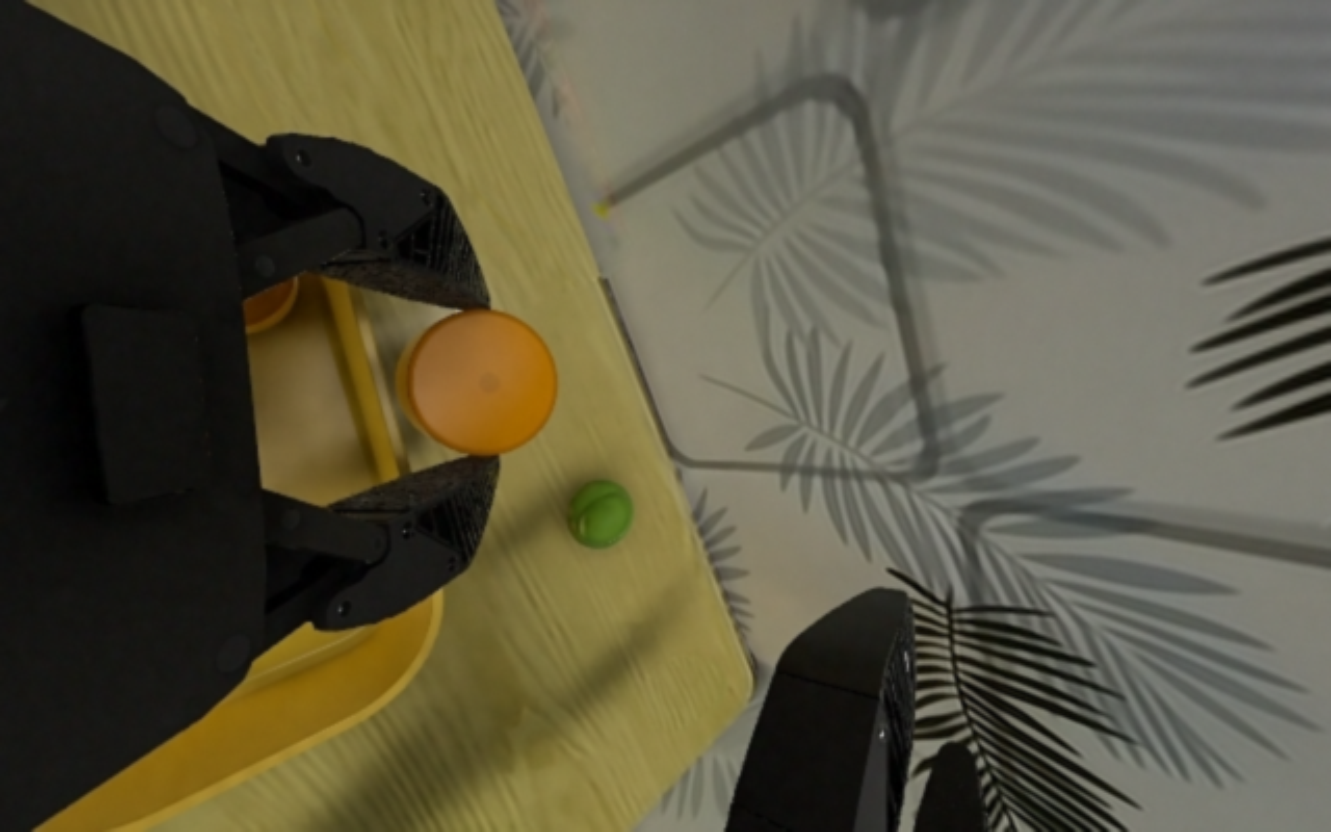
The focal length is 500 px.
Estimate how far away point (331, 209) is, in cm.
10.6
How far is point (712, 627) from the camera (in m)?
0.422
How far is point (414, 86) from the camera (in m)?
0.276
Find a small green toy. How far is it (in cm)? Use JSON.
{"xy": [602, 523], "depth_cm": 31.8}
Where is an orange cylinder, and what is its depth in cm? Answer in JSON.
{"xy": [468, 398], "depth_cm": 18.2}
